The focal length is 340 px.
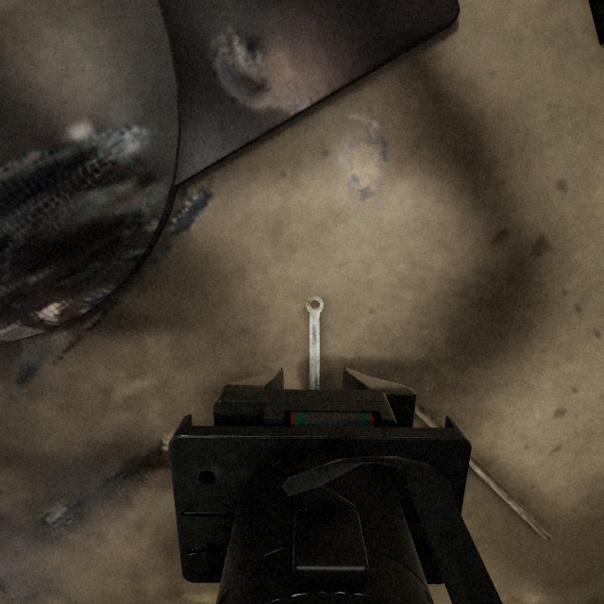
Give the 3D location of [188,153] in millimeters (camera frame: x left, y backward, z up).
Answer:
(68, -204, 88)

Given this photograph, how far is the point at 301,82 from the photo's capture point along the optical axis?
194 mm

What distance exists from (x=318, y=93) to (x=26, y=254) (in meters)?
0.196

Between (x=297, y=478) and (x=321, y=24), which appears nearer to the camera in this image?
(x=297, y=478)

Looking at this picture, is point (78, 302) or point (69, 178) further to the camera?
point (78, 302)

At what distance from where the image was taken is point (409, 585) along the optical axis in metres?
0.077

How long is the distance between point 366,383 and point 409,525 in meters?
0.054

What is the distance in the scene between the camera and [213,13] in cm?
18.5

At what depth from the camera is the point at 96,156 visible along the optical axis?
19.0 cm

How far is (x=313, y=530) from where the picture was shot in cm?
7.8

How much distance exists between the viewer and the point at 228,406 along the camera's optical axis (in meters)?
0.131

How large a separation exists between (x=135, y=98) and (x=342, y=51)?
0.116 m

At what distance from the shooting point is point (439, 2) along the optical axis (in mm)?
185

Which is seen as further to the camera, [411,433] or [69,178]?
[69,178]

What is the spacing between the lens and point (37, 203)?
19.6cm

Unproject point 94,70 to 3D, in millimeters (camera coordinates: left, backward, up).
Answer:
(108, -179, 121)

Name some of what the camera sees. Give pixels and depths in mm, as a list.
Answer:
- long rod [475, 466]: 267 mm

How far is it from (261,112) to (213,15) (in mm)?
53
